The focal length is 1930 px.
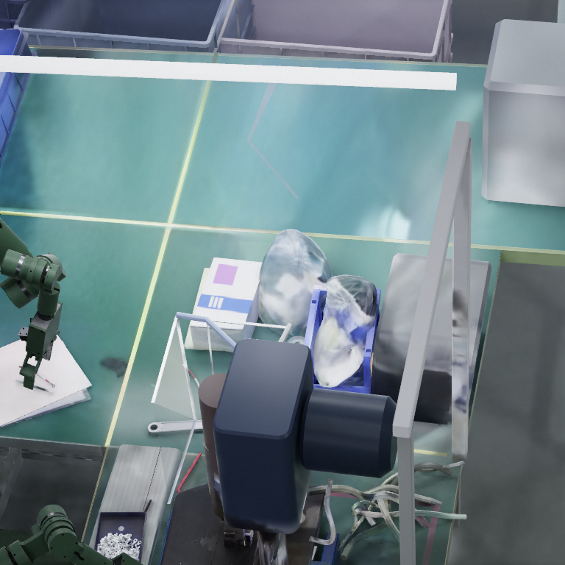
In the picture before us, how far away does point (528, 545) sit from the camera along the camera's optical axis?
5047 mm

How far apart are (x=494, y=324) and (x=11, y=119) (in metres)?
1.533

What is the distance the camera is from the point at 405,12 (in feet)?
18.945

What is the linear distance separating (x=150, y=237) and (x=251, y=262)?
32.6 cm

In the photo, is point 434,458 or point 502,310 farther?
point 502,310

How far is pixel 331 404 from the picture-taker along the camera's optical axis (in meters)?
3.613

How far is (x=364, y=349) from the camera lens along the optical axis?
4.365 meters

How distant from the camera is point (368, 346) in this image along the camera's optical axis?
431.4cm

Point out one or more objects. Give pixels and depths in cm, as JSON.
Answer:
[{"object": "transparent guard panel", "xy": [173, 384], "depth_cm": 382.7}, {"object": "small plastic bag", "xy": [349, 314], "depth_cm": 435.7}]

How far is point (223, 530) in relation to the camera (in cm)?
400.4

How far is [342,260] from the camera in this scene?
4676mm

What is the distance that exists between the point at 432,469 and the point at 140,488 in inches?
24.95

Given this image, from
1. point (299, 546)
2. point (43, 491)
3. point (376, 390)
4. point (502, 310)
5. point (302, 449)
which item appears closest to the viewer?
point (302, 449)

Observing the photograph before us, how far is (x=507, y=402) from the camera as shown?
540.4 cm

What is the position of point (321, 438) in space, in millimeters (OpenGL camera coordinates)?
(72, -289, -3595)

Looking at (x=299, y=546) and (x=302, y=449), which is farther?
(x=299, y=546)

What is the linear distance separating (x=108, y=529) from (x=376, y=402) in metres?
0.790

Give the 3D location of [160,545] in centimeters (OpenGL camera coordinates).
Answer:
(-26.0, -55.8, -410.4)
